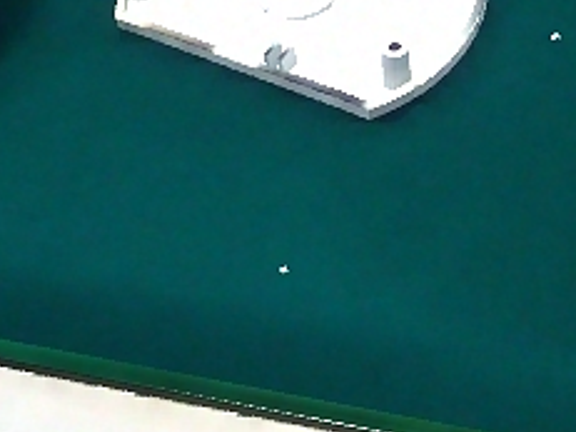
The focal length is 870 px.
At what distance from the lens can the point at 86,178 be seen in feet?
0.604

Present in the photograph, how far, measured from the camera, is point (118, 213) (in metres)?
0.177

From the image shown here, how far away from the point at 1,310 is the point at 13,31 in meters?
0.079

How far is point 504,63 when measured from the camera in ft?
0.607

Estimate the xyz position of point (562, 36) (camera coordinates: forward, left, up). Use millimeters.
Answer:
(187, -58, 38)

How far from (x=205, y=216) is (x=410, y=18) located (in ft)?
0.209

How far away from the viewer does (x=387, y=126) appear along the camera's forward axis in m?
0.180

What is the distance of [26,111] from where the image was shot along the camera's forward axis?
0.653 feet

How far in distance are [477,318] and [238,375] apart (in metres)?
0.043

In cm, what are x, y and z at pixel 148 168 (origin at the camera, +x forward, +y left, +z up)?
(18.3, 2.8, 0.9)

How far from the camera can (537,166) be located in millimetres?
168

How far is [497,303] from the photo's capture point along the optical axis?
15.1 cm

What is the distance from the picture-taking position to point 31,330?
0.163 meters

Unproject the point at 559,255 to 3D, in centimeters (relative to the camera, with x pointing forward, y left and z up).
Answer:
(15.5, -4.9, -0.7)

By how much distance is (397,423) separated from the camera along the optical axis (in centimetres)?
14.0
